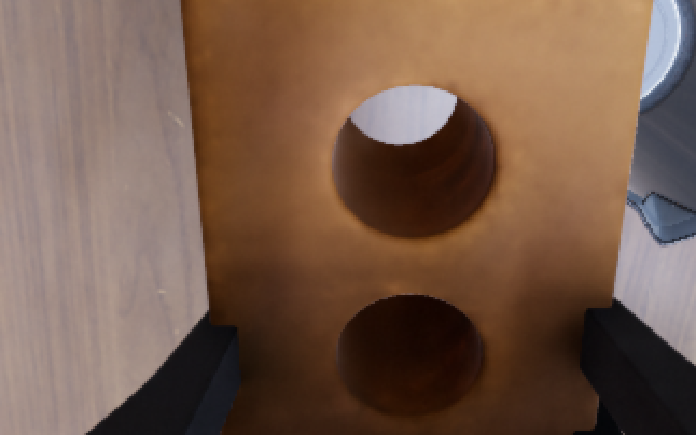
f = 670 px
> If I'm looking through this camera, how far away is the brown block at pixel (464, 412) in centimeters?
Roughly 9.8 cm from the viewpoint.
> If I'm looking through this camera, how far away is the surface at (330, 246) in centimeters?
Roughly 8.7 cm from the viewpoint.
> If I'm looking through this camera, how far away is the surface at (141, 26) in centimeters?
Roughly 26.5 cm from the viewpoint.
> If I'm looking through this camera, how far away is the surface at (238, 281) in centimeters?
Roughly 9.0 cm from the viewpoint.
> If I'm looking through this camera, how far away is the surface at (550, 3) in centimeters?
Roughly 7.3 cm from the viewpoint.
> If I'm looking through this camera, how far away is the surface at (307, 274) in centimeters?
Roughly 8.9 cm from the viewpoint.
